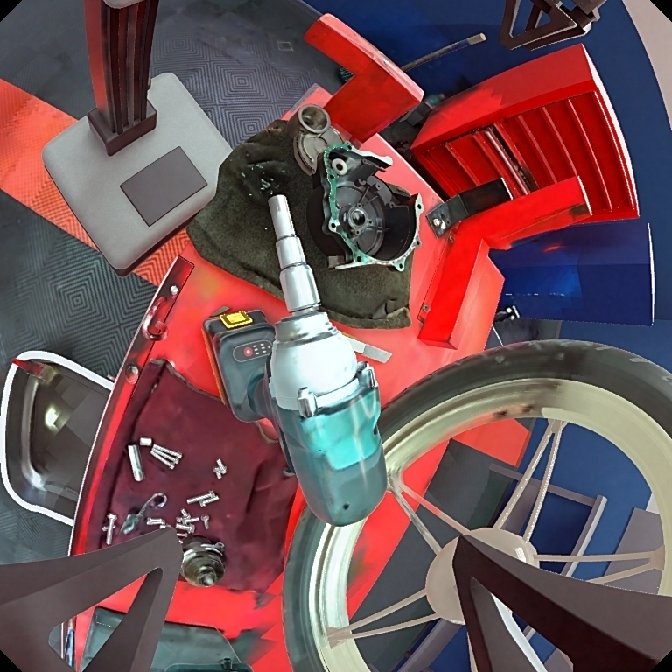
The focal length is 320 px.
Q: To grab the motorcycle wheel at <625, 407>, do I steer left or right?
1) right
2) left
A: 1
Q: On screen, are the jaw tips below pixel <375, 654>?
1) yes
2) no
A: 2
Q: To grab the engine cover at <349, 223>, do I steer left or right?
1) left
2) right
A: 2
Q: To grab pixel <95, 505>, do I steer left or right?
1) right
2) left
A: 2
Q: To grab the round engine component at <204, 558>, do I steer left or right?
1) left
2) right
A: 1
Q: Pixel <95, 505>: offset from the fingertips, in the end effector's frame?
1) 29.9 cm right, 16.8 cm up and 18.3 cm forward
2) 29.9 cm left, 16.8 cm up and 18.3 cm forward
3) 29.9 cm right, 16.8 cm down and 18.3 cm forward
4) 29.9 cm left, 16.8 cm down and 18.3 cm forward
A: 4
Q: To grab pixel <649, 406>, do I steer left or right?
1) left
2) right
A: 2
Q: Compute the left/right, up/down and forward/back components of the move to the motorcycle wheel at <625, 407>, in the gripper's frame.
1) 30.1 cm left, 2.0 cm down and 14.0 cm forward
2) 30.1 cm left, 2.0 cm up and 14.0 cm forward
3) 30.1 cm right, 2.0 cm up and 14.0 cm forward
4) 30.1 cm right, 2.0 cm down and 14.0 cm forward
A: 4
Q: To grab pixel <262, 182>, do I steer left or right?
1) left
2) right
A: 1
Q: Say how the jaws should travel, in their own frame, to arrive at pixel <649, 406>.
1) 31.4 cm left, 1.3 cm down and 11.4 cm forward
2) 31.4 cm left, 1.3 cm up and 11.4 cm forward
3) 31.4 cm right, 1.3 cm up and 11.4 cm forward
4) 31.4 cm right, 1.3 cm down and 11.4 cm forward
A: 4
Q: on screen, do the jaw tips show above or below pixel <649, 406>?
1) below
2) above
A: 1
